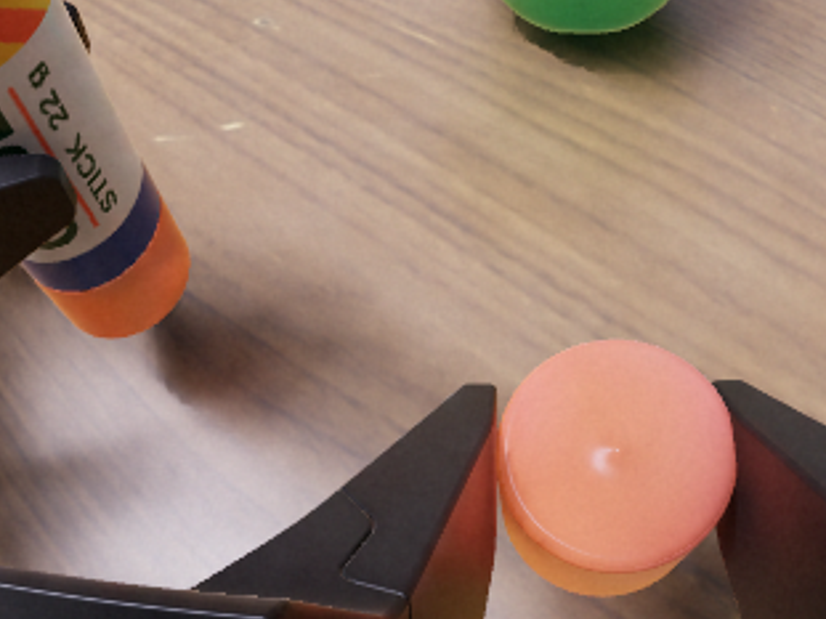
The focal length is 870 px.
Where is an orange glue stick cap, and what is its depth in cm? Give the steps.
Pixel: (601, 458)
Edges: (496, 468), (735, 468)
Apparent span = 735 − 496 = 239 px
Physical span ≈ 2.6 cm
Depth = focal length × physical span / apparent span = 870 × 2.6 / 239 = 9.5 cm
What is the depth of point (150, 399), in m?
0.168
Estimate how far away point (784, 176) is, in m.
0.190
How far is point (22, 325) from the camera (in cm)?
17.8
